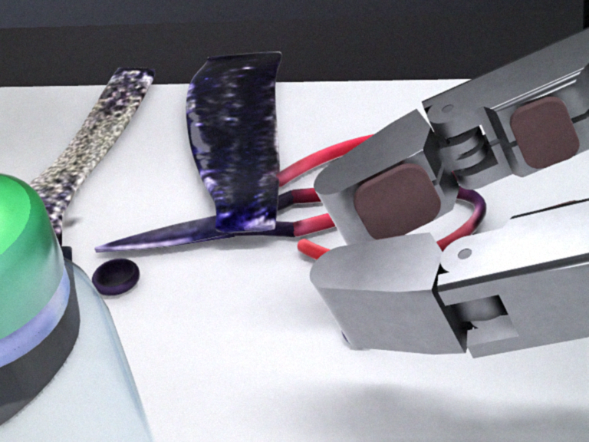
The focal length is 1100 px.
Which is nearer to us in this shot, point [296, 18] or the red handled scissors at [203, 225]?
A) the red handled scissors at [203, 225] B) point [296, 18]

A

camera distance: the speckled strip at [119, 87] less than the dark curved strip at [250, 190]?
A) Yes B) No

B

Estimate the distance between the camera and the dark button at [110, 275].
A) 27 cm B) 97 cm C) 51 cm D) 185 cm

C

Check whether the distance from the camera to point [409, 239] exceeds 18 cm.
A) No B) Yes

B

farther from camera: point [325, 29] than point [146, 124]?
A) No B) Yes

B

Give the 3D distance separating the speckled strip at [119, 87] and the red handled scissors at [203, 225].
A) 15 cm B) 2 cm C) 4 cm D) 7 cm

A

